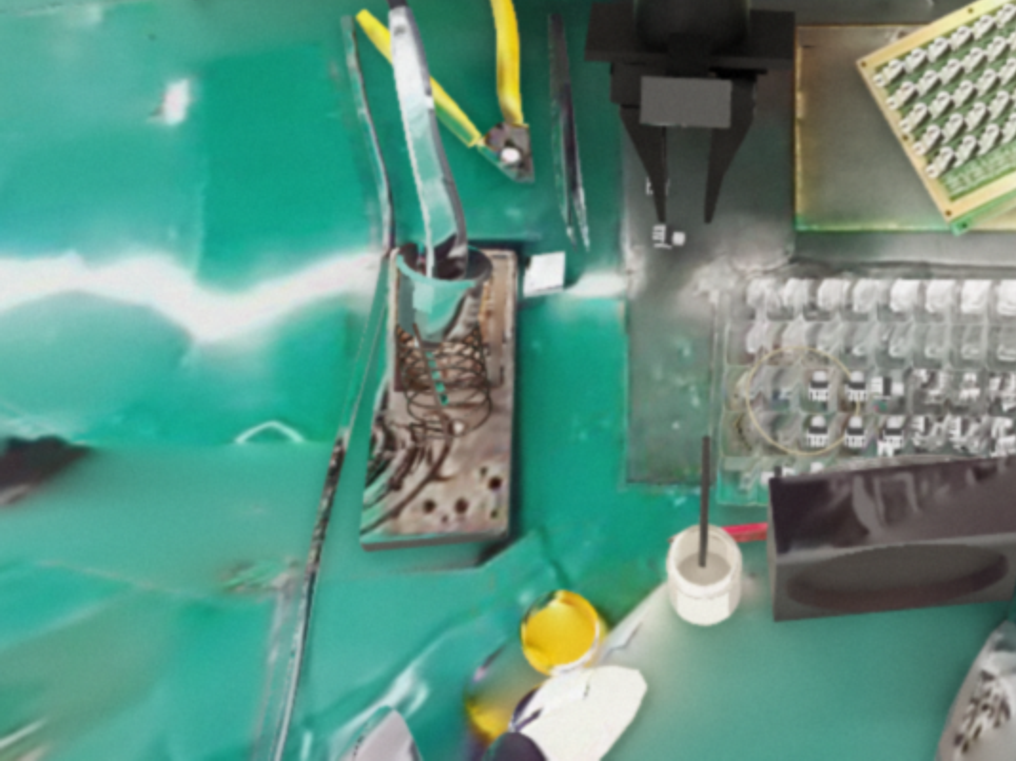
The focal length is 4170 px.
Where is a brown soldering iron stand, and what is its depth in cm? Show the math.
Location: (419, 503)
Edges: (375, 393), (513, 406)
Size in pixels = sqrt((513 - 375)**2 + (406 - 393)**2) = 139 px
Real size ~ 7.0 cm
Depth = focal length * real size / size in pixels = 4170 * 7.0 / 139 = 210.0 cm
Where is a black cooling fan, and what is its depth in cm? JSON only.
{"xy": [851, 526], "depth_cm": 197.8}
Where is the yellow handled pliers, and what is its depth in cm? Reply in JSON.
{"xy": [507, 153], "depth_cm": 216.2}
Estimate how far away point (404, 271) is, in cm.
202.5
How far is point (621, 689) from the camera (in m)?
2.06
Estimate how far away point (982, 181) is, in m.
2.15
